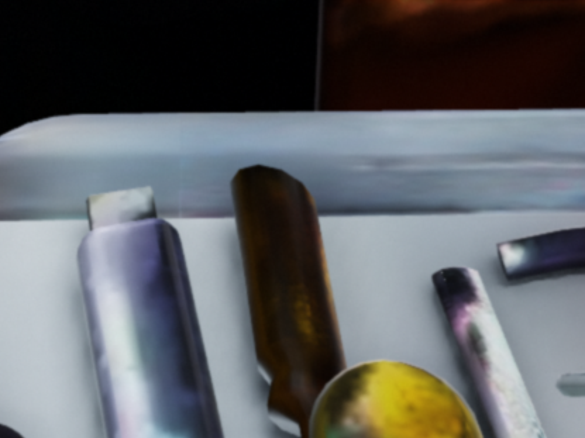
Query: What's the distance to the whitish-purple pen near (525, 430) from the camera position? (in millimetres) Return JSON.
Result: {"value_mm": 356}
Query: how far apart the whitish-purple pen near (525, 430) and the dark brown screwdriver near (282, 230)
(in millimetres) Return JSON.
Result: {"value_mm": 65}
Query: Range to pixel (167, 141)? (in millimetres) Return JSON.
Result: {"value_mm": 421}
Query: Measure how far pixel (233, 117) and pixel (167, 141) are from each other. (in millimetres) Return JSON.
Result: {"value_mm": 19}
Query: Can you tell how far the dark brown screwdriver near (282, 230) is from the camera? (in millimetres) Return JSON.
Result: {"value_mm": 377}
